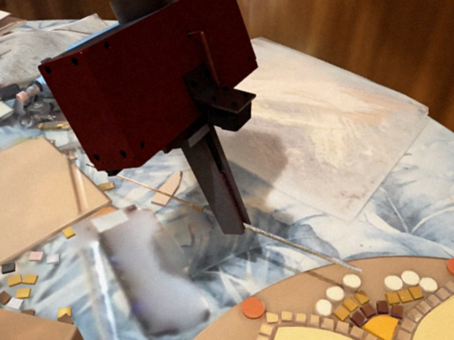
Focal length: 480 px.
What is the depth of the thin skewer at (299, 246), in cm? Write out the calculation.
Actual size: about 10.1 cm
Edge pixels: (243, 224), (361, 271)
Size in the image = sqrt((361 - 243)^2 + (271 - 224)^2) = 127 px
Distance = focal length * actual size / size in the image = 480 * 10.1 / 127 = 38.2 cm
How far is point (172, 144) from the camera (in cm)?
32.3
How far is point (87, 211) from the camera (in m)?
0.470
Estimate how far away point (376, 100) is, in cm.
59.2
